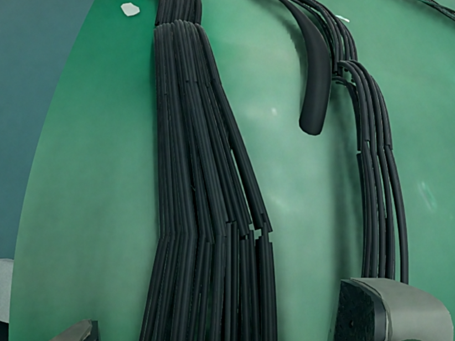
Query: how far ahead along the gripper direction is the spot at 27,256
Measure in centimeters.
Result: approximately 4.1 centimeters
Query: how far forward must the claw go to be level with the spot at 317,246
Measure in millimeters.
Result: approximately 45 millimeters
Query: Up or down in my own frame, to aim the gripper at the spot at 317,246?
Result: up
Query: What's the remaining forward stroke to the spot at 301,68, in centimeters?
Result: approximately 9.8 centimeters
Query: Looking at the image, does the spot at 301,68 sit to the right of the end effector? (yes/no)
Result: yes
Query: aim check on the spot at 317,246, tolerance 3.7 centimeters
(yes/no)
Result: no
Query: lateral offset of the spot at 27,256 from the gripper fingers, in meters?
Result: left by 0.100 meters
